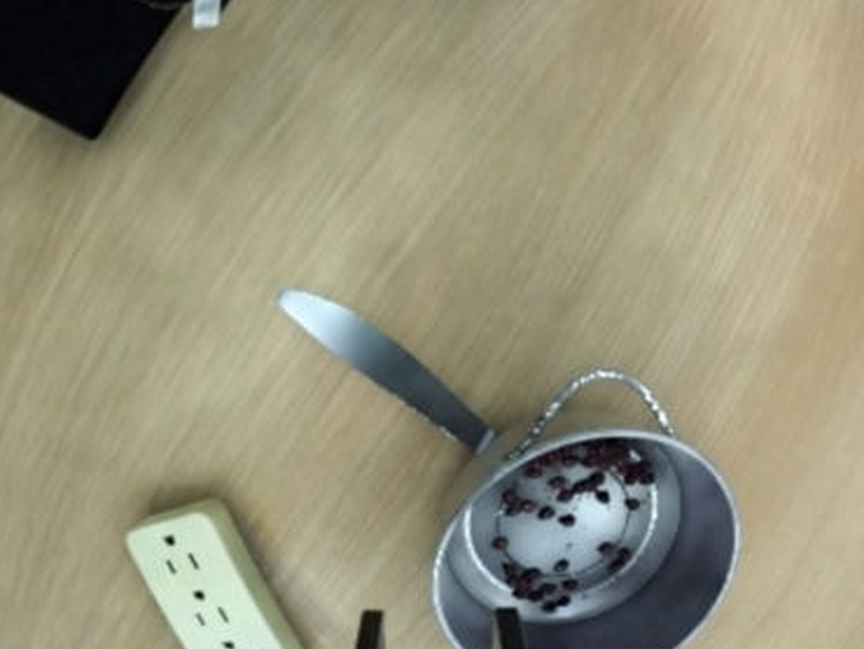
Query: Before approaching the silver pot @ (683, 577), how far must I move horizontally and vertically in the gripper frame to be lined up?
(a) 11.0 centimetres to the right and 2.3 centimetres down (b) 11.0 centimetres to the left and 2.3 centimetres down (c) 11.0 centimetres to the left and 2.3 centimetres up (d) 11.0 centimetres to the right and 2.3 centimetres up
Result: a
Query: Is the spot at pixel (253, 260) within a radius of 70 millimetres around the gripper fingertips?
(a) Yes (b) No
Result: b
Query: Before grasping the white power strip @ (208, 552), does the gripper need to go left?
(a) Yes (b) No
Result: a
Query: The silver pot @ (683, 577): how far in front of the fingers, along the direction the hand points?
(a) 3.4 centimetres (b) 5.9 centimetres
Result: b
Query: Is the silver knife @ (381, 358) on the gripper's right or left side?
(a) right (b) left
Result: b
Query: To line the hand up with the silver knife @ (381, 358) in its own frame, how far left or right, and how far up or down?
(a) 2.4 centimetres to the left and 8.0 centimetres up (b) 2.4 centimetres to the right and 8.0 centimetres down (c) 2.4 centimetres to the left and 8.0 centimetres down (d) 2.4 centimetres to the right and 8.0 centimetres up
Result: a
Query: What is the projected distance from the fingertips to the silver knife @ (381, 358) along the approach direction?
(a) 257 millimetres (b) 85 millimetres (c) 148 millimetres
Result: b
